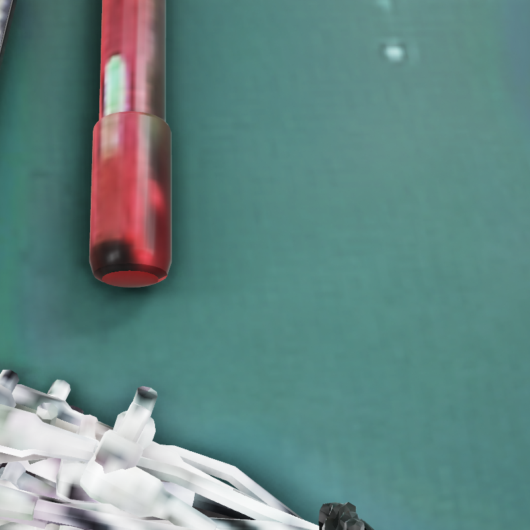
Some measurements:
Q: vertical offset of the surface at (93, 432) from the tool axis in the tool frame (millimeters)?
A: down by 43
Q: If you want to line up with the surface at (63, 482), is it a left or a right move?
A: left
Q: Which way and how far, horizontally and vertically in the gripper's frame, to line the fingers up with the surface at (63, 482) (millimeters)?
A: left by 17; down by 45
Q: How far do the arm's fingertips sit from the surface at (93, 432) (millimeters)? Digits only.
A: 91
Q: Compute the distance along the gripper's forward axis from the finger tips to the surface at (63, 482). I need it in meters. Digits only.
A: 0.065
